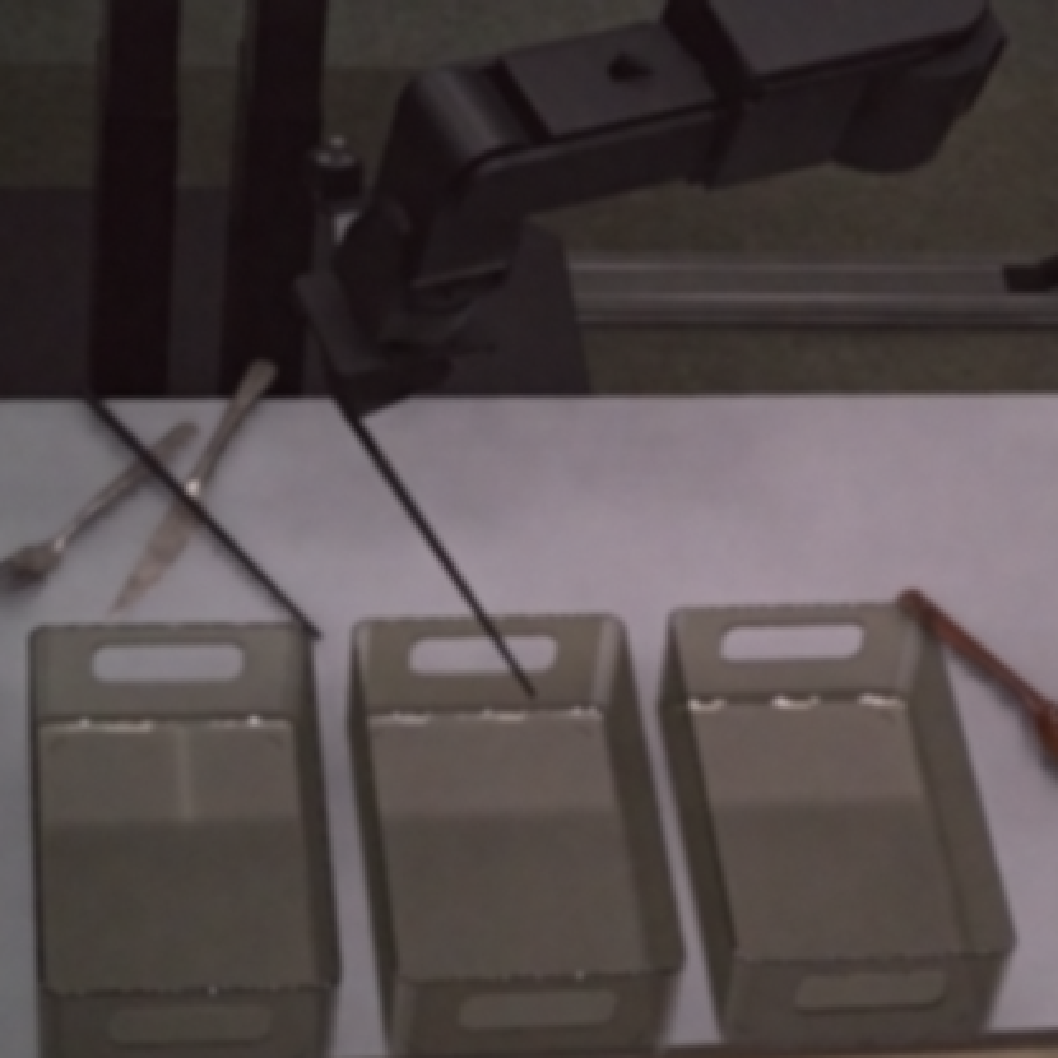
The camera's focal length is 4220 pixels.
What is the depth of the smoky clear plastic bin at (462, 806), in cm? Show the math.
True size ≈ 16.0 cm
Opposite edges: (362, 856), (659, 820)
Apparent size = √((659 − 362)² + (856 − 820)²) = 299 px
Depth = focal length × true size ÷ apparent size = 4220 × 16.0 ÷ 299 = 225.8 cm
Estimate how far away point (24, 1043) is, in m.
2.183
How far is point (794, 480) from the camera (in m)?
2.554
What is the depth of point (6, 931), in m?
2.233
